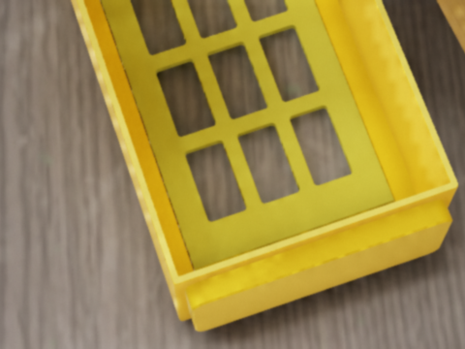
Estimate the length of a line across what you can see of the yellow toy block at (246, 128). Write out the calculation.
True size ≈ 6.5 cm
Endpoints: (128, 169), (411, 72)
Size in pixels = √((411 − 128)² + (169 − 72)²) = 299 px
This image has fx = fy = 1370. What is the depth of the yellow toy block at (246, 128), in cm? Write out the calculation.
Depth = focal length × true size / size in pixels = 1370 × 6.5 / 299 = 29.8 cm
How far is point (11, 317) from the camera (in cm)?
31.5
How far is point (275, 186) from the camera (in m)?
0.32
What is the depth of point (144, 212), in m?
0.31
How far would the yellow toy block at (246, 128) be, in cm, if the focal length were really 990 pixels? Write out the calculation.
Depth = focal length × true size / size in pixels = 990 × 6.5 / 299 = 21.5 cm
